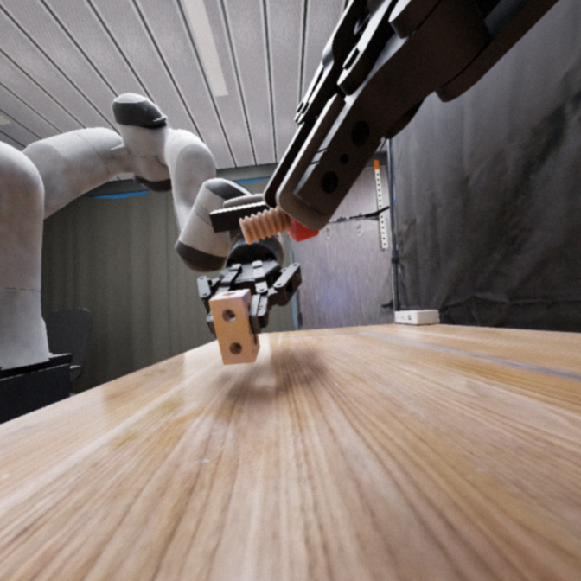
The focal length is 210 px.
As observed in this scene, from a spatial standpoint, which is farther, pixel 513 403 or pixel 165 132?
pixel 165 132

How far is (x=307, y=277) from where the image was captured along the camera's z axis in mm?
2091

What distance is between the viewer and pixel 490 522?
0.070 meters

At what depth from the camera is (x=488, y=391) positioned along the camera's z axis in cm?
17.3

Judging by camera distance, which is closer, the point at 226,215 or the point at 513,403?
the point at 513,403

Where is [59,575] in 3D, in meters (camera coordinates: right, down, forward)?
(-0.067, 0.082, 0.052)

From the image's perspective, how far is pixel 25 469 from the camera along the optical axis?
0.094 m

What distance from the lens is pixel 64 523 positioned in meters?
0.067

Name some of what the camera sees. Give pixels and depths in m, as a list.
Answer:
- red screw [275, 221]: 0.094 m
- wooden block [237, 319]: 0.176 m
- white power outlet box [430, 317]: 0.723 m

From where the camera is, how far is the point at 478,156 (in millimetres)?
606

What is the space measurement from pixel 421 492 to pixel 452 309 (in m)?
0.782

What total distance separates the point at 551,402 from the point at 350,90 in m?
0.216

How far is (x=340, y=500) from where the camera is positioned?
0.078 metres

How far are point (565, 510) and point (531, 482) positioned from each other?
0.012m

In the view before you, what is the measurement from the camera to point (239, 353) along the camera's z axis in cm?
18.3

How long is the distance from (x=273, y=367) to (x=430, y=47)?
0.933ft

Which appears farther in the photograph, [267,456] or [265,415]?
[265,415]

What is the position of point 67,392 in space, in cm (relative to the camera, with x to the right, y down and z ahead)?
(-47.6, 21.7, 39.7)
